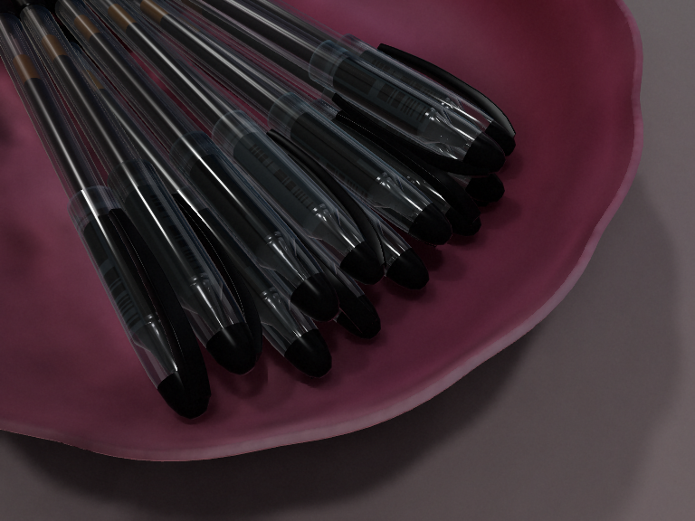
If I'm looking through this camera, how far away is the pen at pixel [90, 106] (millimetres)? 139
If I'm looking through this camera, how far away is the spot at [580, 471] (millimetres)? 139
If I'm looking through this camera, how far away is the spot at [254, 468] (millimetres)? 140
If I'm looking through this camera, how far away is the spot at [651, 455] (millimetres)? 141
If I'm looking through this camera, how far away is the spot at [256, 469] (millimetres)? 140
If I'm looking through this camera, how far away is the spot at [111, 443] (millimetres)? 91
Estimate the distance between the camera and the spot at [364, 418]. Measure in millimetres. 92
